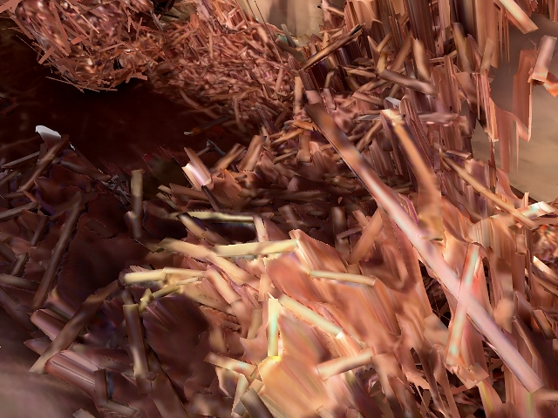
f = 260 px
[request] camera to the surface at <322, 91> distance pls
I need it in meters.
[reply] Roughly 0.113 m
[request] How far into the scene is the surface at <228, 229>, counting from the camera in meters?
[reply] Roughly 0.083 m
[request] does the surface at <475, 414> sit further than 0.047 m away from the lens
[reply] Yes
